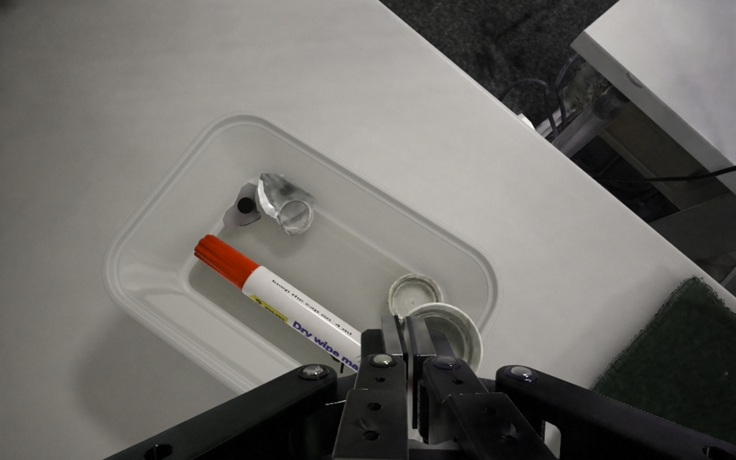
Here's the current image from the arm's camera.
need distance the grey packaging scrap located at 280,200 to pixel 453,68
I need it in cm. ~15.0 cm
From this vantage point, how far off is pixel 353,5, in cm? The depth is 29.9 cm.
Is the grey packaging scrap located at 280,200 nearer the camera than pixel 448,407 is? no
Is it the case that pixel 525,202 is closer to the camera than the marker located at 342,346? no
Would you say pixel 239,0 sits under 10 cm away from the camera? no
